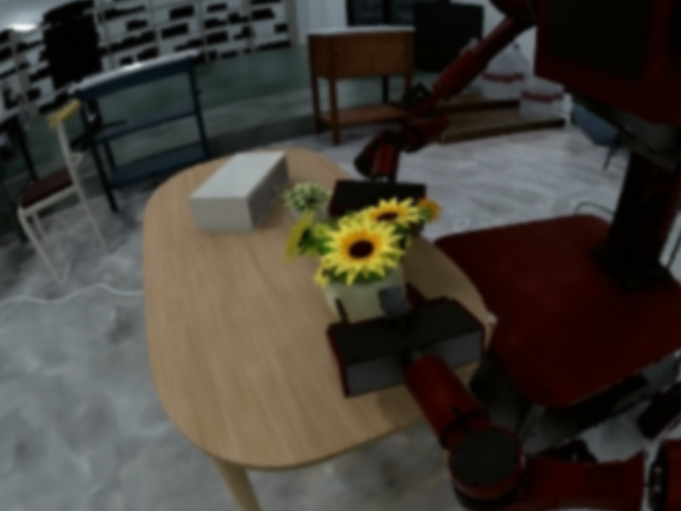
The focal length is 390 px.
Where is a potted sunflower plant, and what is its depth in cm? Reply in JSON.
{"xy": [356, 285], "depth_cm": 51.4}
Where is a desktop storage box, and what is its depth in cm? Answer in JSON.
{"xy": [258, 174], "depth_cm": 80.3}
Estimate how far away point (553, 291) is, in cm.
79.4
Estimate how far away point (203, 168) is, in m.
1.084
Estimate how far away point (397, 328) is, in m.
0.417
